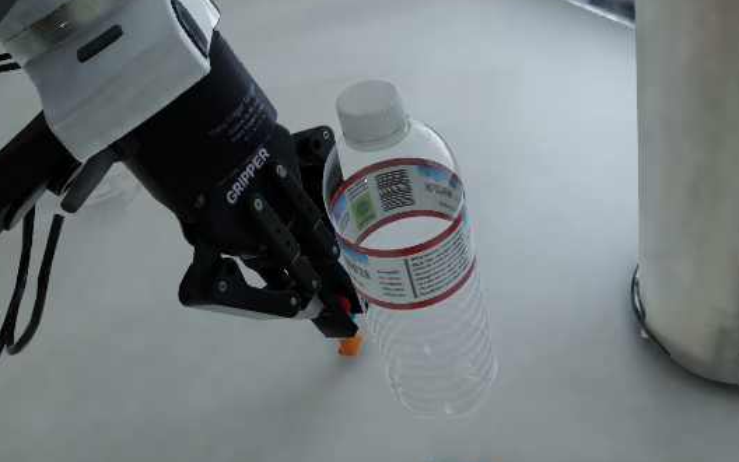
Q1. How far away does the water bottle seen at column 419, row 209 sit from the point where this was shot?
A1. Estimated at 0.349 meters.

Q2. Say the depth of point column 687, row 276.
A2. 0.391 meters.

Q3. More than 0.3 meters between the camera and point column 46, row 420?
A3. yes

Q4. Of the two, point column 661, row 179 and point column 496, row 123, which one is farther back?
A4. Point column 496, row 123 is farther.

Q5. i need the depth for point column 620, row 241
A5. 0.520 meters or so.

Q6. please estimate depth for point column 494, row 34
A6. I'd say 0.725 meters.

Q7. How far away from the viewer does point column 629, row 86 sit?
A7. Around 0.632 meters.

